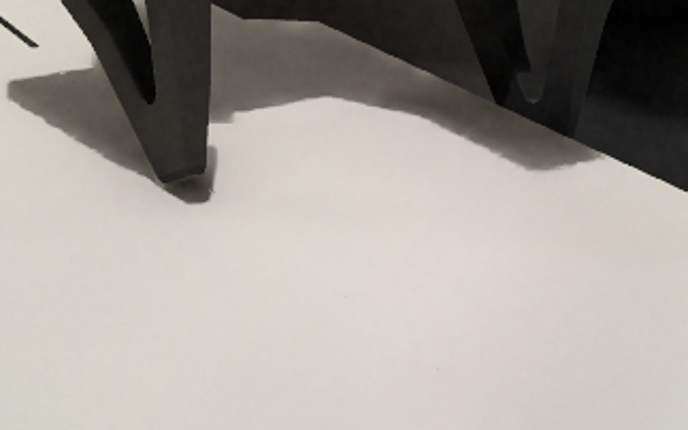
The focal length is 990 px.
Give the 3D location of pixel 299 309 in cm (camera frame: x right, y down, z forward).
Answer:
(-0.7, 1.5, 15.7)

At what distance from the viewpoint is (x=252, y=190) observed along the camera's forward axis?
7.71 inches

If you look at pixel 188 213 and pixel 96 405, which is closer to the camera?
pixel 96 405

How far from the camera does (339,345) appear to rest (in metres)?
0.149

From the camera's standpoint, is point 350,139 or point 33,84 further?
point 33,84

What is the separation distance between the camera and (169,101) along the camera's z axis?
18.3 cm

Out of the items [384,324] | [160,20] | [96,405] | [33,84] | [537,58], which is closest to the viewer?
[96,405]

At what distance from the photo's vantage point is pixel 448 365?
0.145 metres

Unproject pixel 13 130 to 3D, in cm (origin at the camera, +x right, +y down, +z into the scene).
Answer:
(-7.2, -1.8, 21.8)

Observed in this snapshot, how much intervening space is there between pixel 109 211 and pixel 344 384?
0.221 ft

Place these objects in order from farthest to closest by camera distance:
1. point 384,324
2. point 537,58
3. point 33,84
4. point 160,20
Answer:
point 537,58 → point 33,84 → point 160,20 → point 384,324

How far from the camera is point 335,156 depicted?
0.698 ft

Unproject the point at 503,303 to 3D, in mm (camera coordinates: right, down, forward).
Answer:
(26, 14, 161)

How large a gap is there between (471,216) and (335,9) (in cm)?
26.6

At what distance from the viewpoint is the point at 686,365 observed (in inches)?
5.80

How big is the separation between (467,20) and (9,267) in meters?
0.151

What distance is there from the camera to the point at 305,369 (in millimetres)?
143

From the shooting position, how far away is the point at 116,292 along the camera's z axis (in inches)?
6.30

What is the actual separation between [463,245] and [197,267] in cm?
4.8

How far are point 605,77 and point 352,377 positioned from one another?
249 millimetres

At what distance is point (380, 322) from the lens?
0.508 feet

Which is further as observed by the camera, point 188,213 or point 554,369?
point 188,213

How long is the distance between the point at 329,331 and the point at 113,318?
0.109 feet
